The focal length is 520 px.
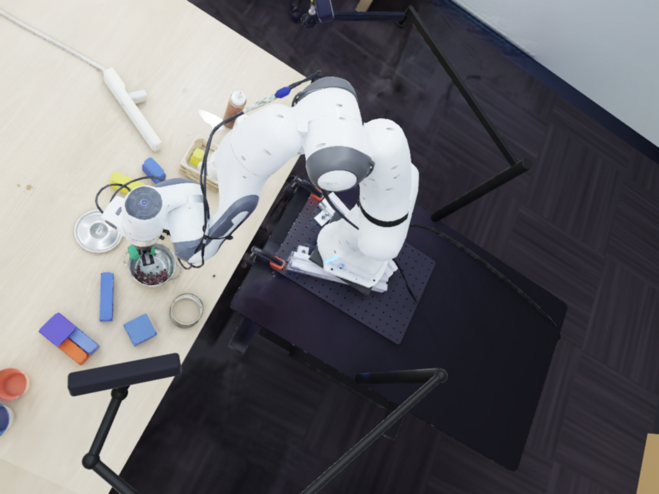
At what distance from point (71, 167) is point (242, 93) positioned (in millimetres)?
515

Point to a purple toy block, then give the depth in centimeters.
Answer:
(56, 334), 125.9 centimeters

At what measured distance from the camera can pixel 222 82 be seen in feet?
5.434

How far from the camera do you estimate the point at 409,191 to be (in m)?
1.101

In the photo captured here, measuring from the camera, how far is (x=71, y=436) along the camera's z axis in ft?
4.210

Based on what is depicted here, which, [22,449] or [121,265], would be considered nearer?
[22,449]

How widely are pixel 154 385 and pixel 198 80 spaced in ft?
3.022

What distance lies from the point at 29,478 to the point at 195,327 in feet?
1.686

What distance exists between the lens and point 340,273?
1.494 m

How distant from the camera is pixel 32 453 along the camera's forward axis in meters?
1.248

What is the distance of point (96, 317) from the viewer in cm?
136.8

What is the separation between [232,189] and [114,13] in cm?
98.4

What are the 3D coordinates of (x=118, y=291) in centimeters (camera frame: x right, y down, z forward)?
(-56.5, 11.8, 140.2)

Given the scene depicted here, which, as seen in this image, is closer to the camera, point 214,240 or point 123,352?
point 214,240

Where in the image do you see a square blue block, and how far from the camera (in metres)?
(141,326), 1.344 metres

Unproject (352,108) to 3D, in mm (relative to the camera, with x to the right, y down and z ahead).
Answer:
(40, -245, 922)

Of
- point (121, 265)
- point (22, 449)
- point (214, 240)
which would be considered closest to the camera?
point (214, 240)

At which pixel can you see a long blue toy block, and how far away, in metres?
(108, 276), 1.366 metres

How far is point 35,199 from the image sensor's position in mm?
1389

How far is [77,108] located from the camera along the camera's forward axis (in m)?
1.486

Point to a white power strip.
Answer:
(152, 141)
